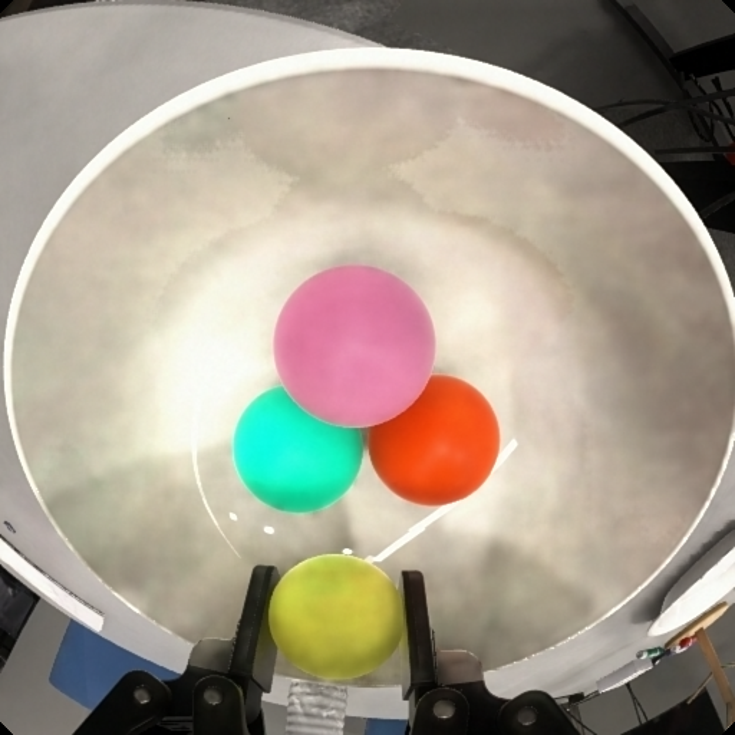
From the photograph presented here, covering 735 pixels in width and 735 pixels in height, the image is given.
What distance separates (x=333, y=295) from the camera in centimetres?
6.9

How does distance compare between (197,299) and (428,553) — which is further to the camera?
(428,553)

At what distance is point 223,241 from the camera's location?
71mm

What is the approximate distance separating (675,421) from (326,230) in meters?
0.098

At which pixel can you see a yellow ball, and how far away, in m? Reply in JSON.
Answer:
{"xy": [335, 636], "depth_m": 0.067}

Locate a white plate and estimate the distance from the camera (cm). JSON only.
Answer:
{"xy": [681, 602], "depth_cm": 25.2}

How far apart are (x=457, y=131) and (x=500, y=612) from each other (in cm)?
14.8

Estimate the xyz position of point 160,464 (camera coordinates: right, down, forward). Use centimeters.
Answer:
(-7.1, 3.3, 10.3)

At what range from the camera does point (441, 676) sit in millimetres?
61

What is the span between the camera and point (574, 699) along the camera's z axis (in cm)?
44.7

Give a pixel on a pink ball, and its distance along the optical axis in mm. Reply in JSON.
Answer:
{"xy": [361, 322], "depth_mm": 67}

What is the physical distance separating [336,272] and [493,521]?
0.112 m

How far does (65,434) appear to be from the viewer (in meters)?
0.066

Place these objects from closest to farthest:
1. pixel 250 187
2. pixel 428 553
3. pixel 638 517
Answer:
pixel 250 187, pixel 638 517, pixel 428 553

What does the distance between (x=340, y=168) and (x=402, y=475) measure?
72 millimetres

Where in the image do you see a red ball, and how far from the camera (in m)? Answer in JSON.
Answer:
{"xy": [431, 432], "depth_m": 0.084}

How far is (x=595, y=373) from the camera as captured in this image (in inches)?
3.40

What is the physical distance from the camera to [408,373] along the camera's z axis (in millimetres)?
71

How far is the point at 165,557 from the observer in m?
0.098

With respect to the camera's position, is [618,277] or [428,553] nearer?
[618,277]

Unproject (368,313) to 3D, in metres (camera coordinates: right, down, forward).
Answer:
(0.000, -0.010, 0.067)
